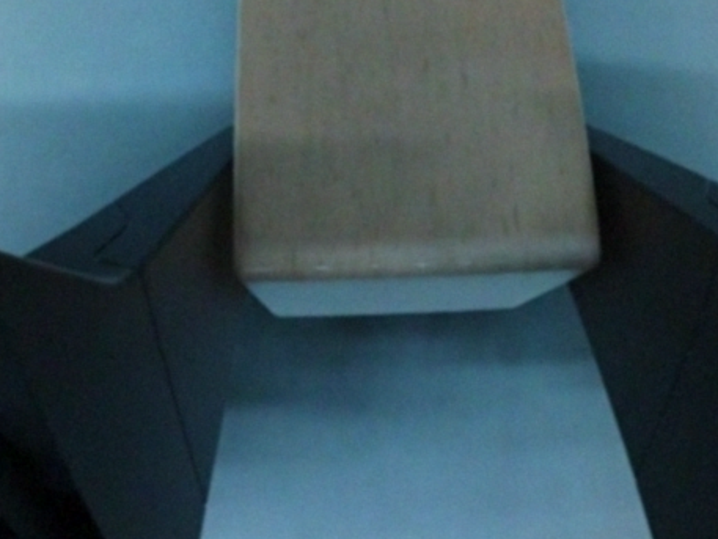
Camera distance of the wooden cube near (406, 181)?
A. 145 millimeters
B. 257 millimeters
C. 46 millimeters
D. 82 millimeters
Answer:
D
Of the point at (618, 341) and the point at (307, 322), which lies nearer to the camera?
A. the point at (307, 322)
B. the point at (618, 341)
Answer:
B
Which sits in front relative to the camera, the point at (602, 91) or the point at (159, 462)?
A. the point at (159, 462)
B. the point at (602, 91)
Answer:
A
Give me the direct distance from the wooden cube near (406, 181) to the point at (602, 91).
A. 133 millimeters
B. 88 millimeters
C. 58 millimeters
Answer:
B
